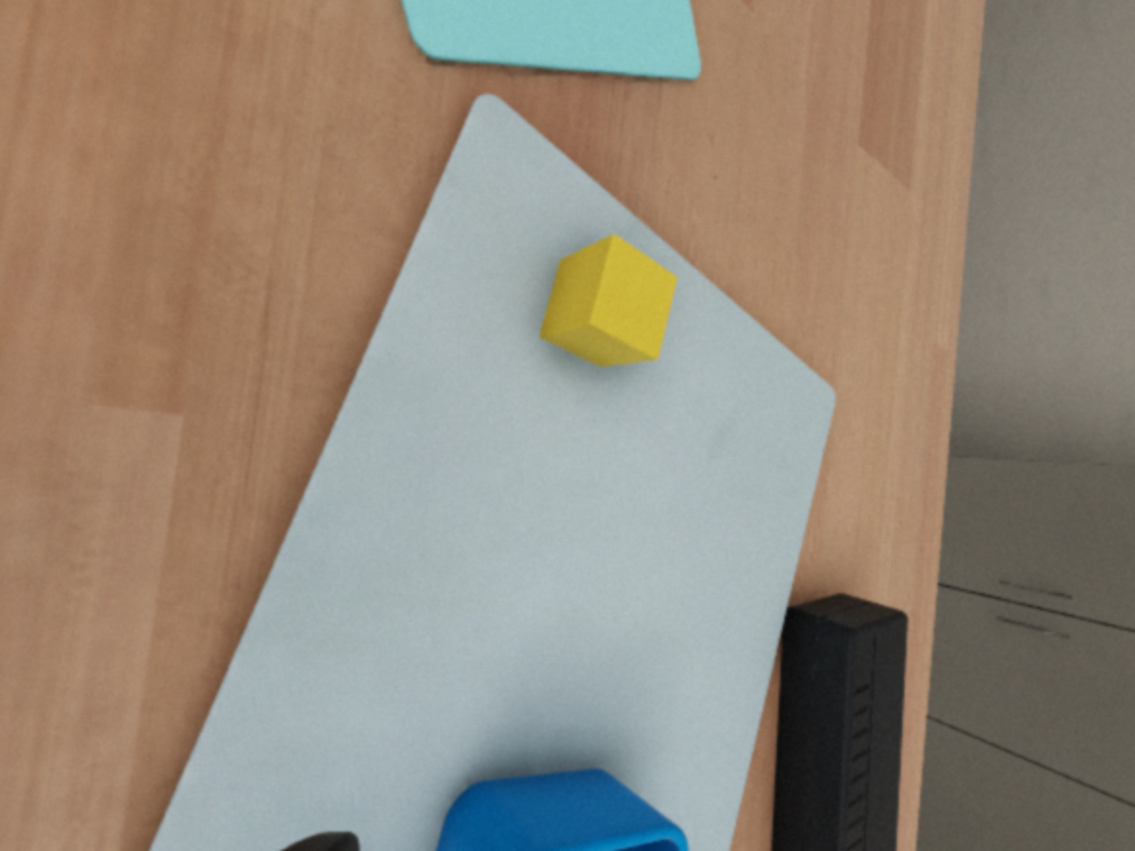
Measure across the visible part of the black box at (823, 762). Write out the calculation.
Actual span ≈ 5.6 cm
Endpoints: (775, 760), (900, 766)
Span in the image = √((900 - 775)² + (766 - 760)²) = 125 px
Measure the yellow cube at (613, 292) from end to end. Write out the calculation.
Actual span ≈ 3.4 cm
Endpoints: (594, 362), (627, 242)
Span in the image = √((627 - 594)² + (362 - 242)²) = 124 px
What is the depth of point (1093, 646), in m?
1.229
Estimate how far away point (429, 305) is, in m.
0.121
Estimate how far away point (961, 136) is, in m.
0.314
